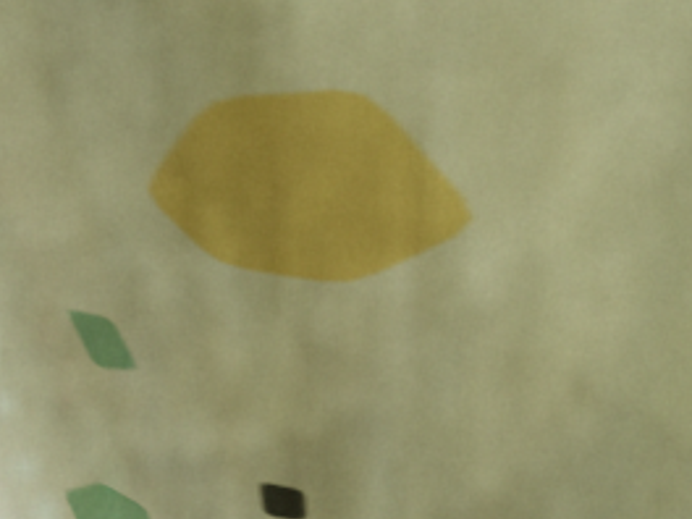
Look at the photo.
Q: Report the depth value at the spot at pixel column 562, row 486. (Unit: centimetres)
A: Around 8.9 cm.
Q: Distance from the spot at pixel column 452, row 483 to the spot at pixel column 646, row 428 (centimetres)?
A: About 0.9 cm apart.
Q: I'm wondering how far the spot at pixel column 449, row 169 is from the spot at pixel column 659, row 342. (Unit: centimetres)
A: roughly 1.4 cm
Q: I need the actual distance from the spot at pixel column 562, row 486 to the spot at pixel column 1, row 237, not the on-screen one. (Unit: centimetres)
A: approx 2.7 cm
